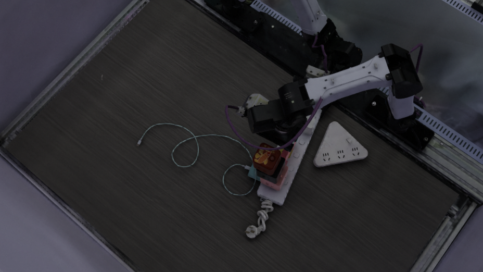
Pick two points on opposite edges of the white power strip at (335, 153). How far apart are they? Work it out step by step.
True span ≈ 11.7 cm
Edge pixels: (323, 166), (352, 136)
Apparent span = √((352 − 323)² + (166 − 136)²) = 42 px
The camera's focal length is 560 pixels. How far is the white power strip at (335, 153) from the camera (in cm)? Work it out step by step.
Depth = focal length × true span / apparent span = 560 × 11.7 / 42 = 156.0 cm
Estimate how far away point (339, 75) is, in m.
1.207
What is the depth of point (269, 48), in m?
1.726
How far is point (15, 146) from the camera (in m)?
1.642
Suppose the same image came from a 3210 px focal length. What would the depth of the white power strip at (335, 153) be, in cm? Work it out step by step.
Depth = focal length × true span / apparent span = 3210 × 11.7 / 42 = 894.2 cm
